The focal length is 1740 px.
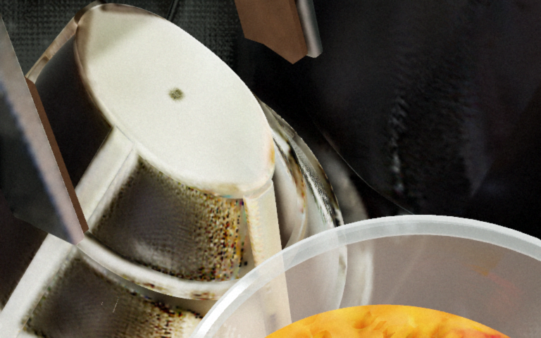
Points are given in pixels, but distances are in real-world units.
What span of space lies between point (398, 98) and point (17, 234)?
5.00 inches

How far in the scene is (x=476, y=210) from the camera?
22.00 inches

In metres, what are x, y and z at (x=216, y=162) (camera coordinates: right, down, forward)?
(-0.014, -0.002, 0.460)

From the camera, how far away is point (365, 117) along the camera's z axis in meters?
0.556

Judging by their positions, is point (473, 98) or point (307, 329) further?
point (473, 98)

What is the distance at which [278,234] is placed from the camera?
478mm

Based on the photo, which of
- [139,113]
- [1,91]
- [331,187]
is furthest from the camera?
[331,187]

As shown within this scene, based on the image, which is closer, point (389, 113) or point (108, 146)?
point (108, 146)

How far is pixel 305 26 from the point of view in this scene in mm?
488

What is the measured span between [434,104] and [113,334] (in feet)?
0.402

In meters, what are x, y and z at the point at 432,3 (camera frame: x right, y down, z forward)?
(0.048, -0.049, 0.511)

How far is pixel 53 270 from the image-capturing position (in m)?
0.489

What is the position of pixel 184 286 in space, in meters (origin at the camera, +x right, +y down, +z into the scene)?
(-0.024, 0.032, 0.478)

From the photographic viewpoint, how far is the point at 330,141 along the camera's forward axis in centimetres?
57.5

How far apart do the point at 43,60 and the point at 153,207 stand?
0.066 meters

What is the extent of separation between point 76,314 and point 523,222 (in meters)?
0.155

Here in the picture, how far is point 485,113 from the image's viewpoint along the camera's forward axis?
20.70 inches

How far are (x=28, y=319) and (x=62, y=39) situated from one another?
0.082 m

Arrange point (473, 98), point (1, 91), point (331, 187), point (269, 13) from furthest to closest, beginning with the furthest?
point (331, 187) > point (473, 98) > point (269, 13) > point (1, 91)

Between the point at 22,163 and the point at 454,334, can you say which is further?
the point at 454,334

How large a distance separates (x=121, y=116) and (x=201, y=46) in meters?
0.033

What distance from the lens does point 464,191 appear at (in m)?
0.553

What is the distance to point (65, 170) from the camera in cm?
44.0
